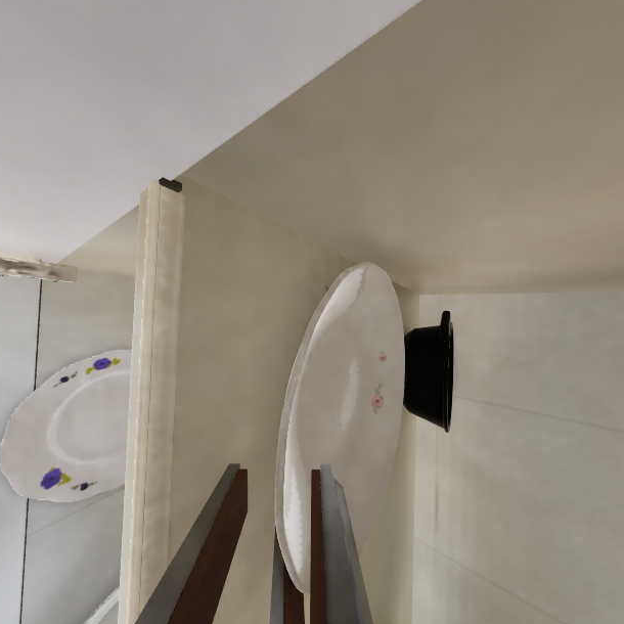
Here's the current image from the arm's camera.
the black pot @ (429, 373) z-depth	30.5 cm.
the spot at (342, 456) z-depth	17.3 cm.
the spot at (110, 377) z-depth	33.4 cm.
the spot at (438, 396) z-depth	29.5 cm.
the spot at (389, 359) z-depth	22.0 cm.
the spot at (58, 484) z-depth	28.3 cm.
